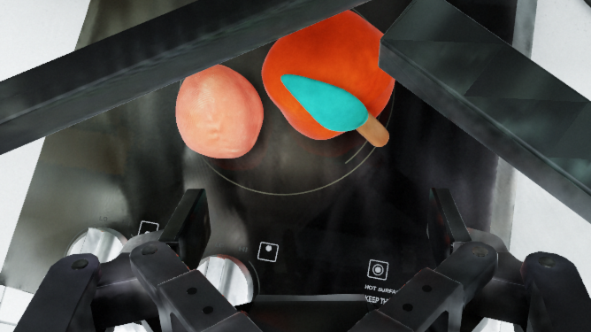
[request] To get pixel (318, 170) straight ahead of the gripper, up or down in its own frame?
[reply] down
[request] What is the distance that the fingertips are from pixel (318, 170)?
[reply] about 11.3 centimeters
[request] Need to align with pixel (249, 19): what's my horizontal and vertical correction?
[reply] left: 2.9 centimeters, up: 6.7 centimeters
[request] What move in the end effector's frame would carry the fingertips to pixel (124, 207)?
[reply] left: 12.9 centimeters, down: 6.5 centimeters, forward: 9.4 centimeters
